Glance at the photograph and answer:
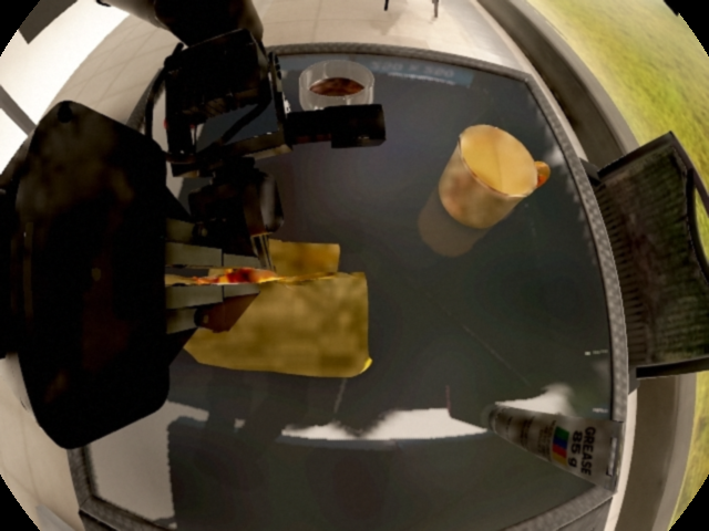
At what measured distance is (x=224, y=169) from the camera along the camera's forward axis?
193 millimetres

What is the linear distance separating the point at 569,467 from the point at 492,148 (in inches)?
12.85

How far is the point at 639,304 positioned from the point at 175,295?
72.7 cm

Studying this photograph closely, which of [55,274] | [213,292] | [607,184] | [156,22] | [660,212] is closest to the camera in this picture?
[55,274]

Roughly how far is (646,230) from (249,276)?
72.3cm

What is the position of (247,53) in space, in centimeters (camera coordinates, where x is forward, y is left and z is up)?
(16.5, 8.3, 16.4)

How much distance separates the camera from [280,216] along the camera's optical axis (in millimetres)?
248

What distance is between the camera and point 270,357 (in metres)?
0.216

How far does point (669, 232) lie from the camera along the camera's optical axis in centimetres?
31.8

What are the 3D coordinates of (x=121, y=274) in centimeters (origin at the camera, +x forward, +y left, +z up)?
(5.4, 5.8, -0.2)

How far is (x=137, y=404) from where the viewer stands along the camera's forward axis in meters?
0.053

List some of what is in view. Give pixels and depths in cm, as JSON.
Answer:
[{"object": "cream mug", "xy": [499, 181], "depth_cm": 31.5}]

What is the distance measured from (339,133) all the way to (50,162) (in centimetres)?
18.5

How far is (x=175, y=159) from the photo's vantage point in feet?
0.551

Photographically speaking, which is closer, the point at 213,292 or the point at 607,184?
the point at 213,292

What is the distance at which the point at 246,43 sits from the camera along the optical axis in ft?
0.557

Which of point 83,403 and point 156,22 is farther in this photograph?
point 156,22

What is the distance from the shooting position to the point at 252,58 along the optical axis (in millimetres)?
167
